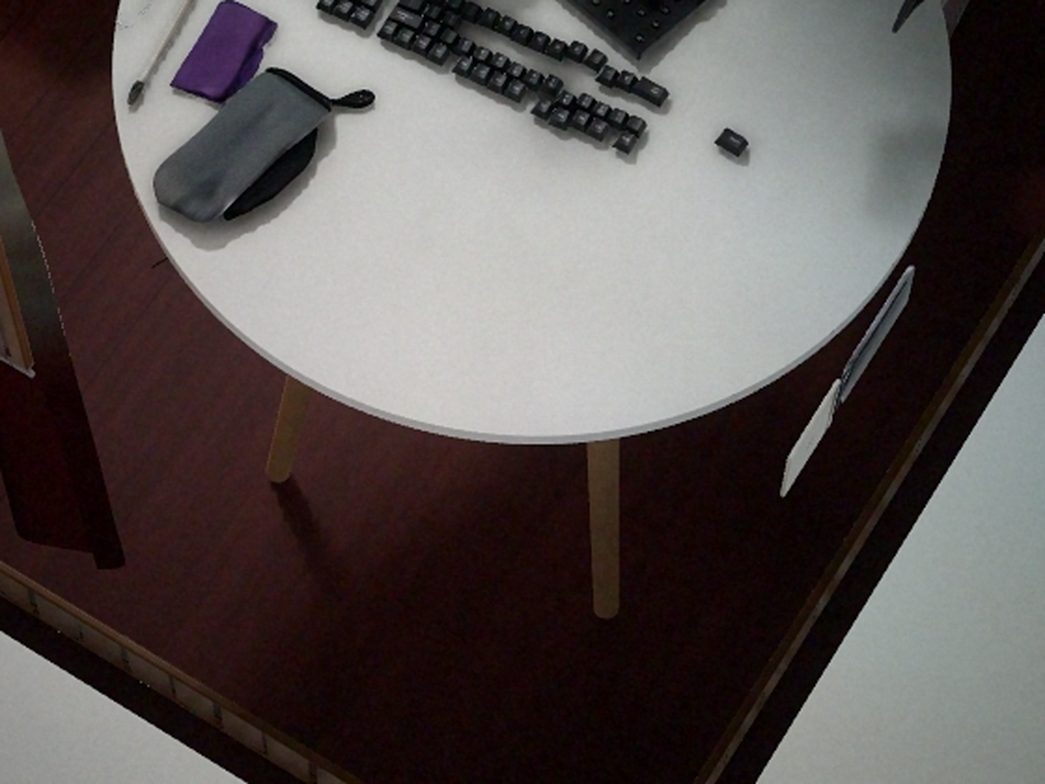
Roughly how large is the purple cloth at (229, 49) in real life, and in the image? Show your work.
True size ≈ 10.1 cm
Endpoints: (201, 96), (254, 11)
Apparent size = √((254 − 201)² + (96 − 11)²) = 100 px
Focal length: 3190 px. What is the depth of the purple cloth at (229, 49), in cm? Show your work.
Distance from the camera = focal length × true size / apparent size = 3190 × 10.1 / 100 = 322.2 cm
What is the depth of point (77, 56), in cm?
392.6
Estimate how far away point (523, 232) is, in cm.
297.4
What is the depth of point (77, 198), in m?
3.84
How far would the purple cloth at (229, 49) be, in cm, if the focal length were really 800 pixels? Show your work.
Distance from the camera = focal length × true size / apparent size = 800 × 10.1 / 100 = 80.8 cm
